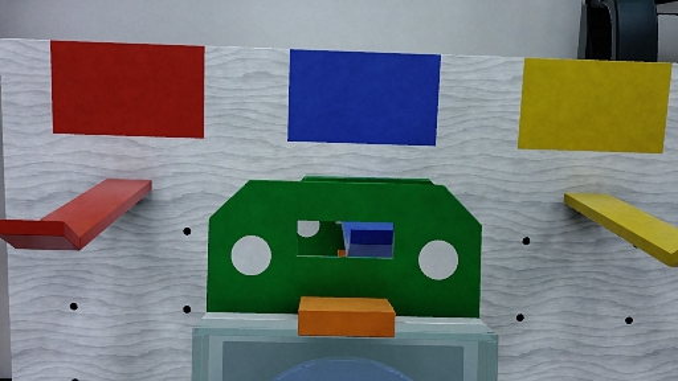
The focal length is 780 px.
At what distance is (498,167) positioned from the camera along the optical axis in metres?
0.384

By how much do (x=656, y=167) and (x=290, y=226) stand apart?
240 millimetres

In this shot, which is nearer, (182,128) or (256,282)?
(256,282)

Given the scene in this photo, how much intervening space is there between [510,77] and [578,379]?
0.524ft

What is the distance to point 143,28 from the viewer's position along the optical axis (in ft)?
3.257

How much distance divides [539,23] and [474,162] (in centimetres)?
66.1

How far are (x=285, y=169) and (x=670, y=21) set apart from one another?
77.5cm

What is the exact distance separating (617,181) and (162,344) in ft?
0.790

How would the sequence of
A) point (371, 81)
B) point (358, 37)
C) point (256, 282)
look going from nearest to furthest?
point (256, 282) → point (371, 81) → point (358, 37)

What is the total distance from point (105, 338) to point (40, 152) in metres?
0.097

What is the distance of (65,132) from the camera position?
1.230 ft

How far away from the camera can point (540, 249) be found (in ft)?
1.285

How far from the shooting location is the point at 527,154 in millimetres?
383

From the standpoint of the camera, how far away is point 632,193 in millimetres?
388

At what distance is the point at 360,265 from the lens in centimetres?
21.8

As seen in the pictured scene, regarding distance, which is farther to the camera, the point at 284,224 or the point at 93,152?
the point at 93,152

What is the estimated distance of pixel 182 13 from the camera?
989mm

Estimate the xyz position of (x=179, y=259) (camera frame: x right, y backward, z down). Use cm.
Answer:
(-7.9, -38.7, 3.4)

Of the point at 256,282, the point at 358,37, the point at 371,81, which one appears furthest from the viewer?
the point at 358,37

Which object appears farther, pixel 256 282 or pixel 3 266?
pixel 3 266

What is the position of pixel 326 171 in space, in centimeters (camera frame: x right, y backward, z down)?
(-0.6, -38.2, -0.9)

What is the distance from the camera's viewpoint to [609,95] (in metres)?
0.379

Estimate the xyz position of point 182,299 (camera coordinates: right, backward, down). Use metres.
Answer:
(-0.078, -0.391, 0.054)
